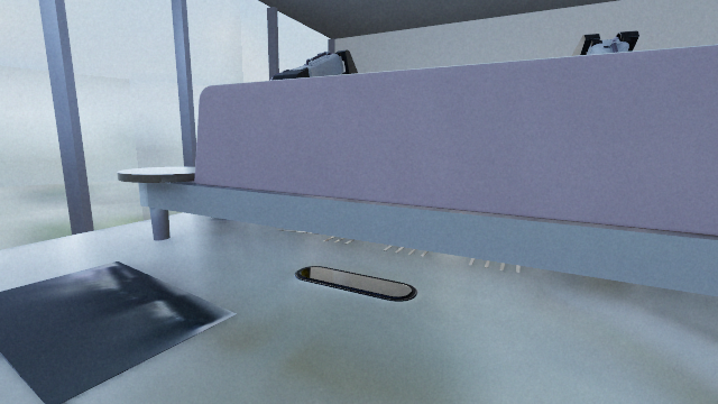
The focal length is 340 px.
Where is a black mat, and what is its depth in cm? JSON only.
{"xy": [61, 364], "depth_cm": 34.0}
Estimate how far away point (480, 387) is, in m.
0.319
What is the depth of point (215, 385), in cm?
31.7
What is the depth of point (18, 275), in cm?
56.2
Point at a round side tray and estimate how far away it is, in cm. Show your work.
Position in the image: (150, 177)
Edge pixels: (118, 175), (194, 175)
Span in pixels = 194 - 118 = 76 px
Physical span ≈ 13.8 cm
Distance = focal length · physical span / span in pixels = 340 · 13.8 / 76 = 61.7 cm
